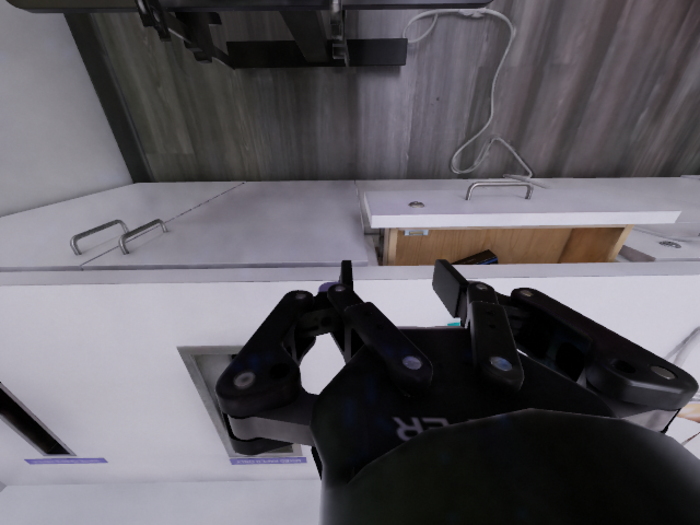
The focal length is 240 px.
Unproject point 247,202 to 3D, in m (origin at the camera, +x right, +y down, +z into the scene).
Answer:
(-0.293, -0.171, 0.701)

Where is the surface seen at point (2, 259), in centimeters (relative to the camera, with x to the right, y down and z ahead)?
(-56.2, -0.4, 39.6)

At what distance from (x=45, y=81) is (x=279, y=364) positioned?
121.0 centimetres

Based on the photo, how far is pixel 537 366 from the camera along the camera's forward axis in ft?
0.255

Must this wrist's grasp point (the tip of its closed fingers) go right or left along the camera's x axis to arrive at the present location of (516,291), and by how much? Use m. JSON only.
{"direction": "right", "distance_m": 0.050}

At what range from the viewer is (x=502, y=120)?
39.51 inches

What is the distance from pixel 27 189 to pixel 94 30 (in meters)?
0.633

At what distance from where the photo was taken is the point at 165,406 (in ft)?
1.506

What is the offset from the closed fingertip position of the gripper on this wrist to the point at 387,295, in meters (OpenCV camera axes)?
(0.024, 0.042, 0.175)

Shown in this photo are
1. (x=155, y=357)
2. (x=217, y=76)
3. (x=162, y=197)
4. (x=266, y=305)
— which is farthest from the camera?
(x=217, y=76)

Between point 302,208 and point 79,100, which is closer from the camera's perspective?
point 302,208

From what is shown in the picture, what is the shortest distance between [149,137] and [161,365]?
1.057 m

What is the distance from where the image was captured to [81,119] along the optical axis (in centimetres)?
80.8

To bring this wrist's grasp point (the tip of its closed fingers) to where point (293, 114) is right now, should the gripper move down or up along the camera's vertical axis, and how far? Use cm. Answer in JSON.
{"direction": "up", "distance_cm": 60.1}

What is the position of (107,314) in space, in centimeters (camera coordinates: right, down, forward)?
(-35.1, 7.5, 35.5)

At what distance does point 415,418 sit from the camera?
62 mm

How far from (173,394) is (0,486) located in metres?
0.623

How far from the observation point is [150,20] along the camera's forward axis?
26.3 cm

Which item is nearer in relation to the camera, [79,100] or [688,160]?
[79,100]

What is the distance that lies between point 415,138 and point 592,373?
112.1 cm

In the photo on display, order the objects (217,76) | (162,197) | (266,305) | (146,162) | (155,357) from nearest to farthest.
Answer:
(266,305) → (155,357) → (162,197) → (217,76) → (146,162)

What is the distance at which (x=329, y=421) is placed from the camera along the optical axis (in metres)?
0.062

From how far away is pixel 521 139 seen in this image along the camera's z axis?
1.037 metres

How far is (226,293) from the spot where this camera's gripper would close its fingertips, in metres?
0.265

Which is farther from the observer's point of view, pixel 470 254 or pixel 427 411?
pixel 470 254

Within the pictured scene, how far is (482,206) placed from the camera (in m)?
0.380

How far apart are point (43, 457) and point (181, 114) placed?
111.4 cm
